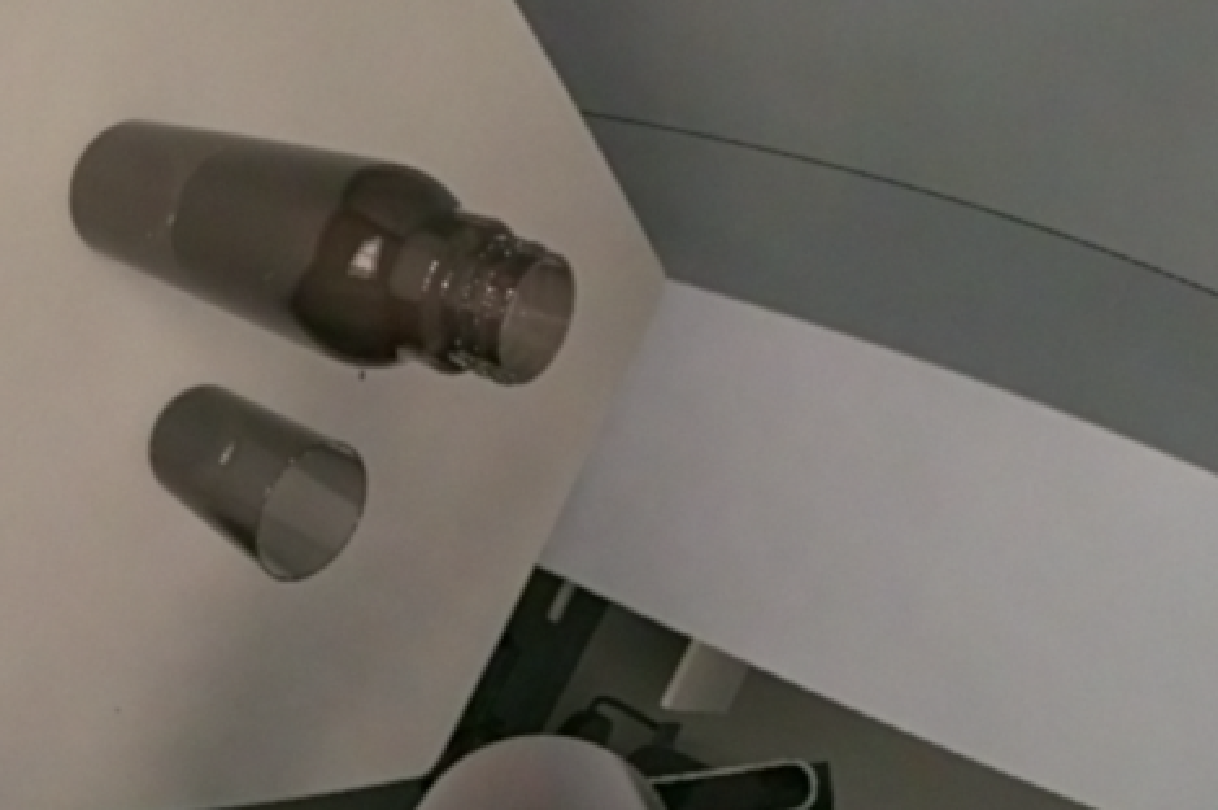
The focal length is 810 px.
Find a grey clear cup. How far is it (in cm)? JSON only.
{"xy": [258, 453], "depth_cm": 34.0}
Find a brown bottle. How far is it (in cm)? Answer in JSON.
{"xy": [229, 198], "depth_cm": 23.5}
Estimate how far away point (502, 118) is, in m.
0.526
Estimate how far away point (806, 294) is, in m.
0.823
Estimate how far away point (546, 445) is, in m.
0.767
